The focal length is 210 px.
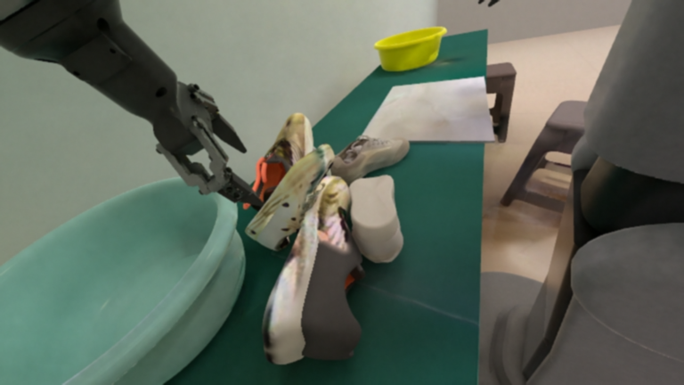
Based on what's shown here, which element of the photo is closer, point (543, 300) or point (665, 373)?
point (665, 373)

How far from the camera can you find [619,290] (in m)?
0.177

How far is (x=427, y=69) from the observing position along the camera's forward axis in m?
1.124

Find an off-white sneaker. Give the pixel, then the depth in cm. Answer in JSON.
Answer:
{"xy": [373, 222], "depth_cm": 29.3}

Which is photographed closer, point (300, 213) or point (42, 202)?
point (300, 213)

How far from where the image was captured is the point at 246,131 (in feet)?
2.567

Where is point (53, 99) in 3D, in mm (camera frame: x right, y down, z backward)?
(-562, -182, -407)

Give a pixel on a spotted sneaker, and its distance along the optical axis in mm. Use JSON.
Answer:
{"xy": [272, 234], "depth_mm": 382}

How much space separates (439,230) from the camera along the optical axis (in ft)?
1.257

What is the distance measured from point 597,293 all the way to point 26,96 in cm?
87.5

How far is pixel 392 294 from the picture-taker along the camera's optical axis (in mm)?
319

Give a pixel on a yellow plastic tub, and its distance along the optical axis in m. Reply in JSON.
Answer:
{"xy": [404, 58], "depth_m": 1.132}

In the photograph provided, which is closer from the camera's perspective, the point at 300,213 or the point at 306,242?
the point at 306,242

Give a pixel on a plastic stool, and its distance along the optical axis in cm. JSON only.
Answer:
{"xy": [560, 139], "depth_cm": 92.2}

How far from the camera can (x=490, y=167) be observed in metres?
1.513

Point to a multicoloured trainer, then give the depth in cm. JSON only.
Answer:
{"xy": [313, 331], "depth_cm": 21.6}

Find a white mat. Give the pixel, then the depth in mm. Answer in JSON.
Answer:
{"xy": [461, 123], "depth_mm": 628}

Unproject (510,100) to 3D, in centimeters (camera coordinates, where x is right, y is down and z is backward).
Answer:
(121.7, -66.5, -150.4)

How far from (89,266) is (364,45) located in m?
1.775

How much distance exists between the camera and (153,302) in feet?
1.287

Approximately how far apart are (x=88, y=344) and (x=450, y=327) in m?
0.571

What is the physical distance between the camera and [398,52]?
3.675 ft

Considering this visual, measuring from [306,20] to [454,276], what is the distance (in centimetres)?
118.6
